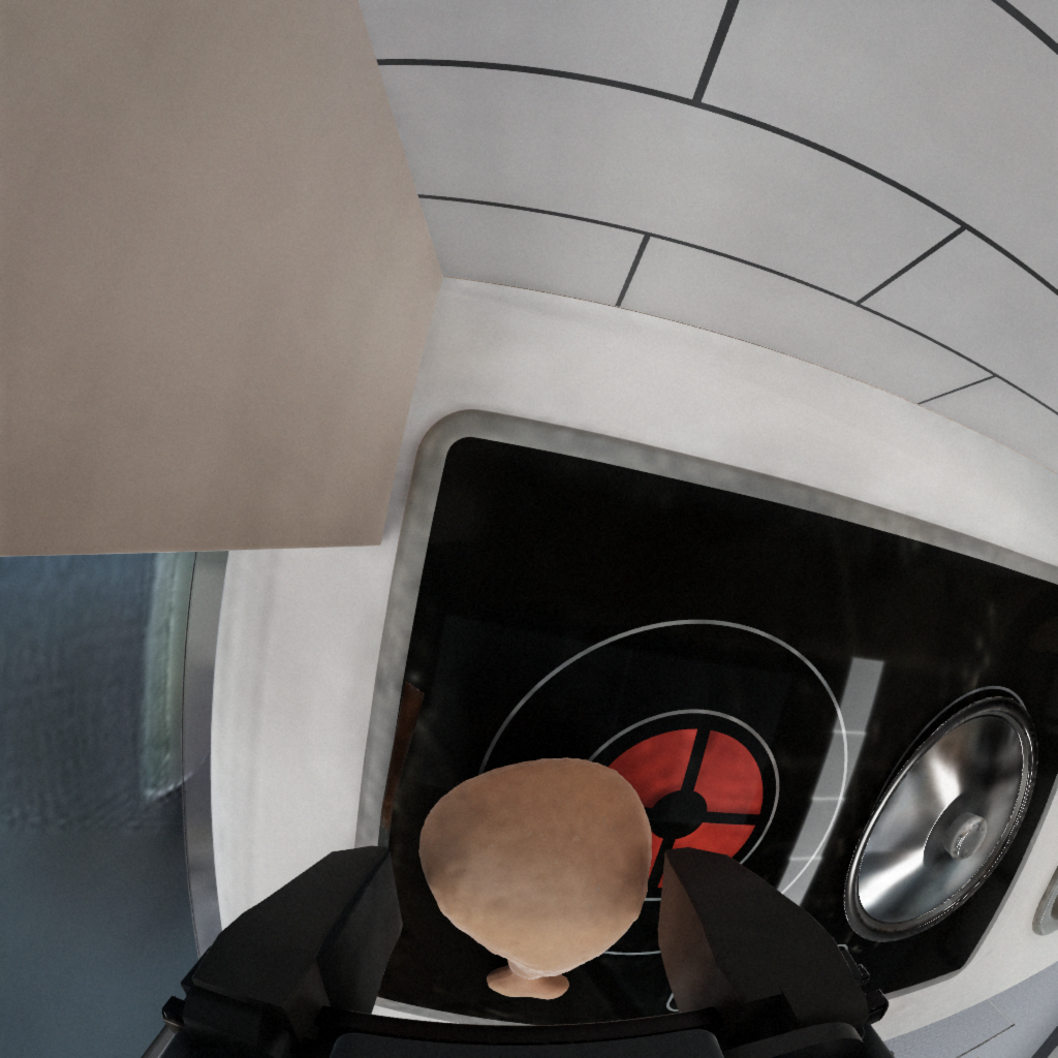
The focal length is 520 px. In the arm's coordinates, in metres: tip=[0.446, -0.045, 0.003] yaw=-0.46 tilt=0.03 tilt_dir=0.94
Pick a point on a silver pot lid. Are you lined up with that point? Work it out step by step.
Silver pot lid: pixel (967, 776)
Where the gripper would land: (526, 809)
Offset right in the image ≈ 0.148 m
Offset up in the image ≈ -0.010 m (measured in the arm's xy plane; from this camera angle, the point appears above the landing spot)
Image right, in the arm's axes = (cos(yaw), sin(yaw)) = (cos(-0.46), sin(-0.46)) = (0.896, -0.444)
Image up, in the arm's axes = (-sin(yaw), cos(yaw)) = (0.444, 0.896)
Move = offset right × image right + offset up × image up = 0.148 × (0.896, -0.444) + (-0.010) × (0.444, 0.896) = (0.128, -0.075) m
Target = tip + move = (0.446, -0.045) + (0.128, -0.075) = (0.574, -0.120) m
Length of the move = √(0.128² + (-0.075)²) = 0.148 m
Lined up (within 0.02 m)? 0.148 ≥ 0.02, so no
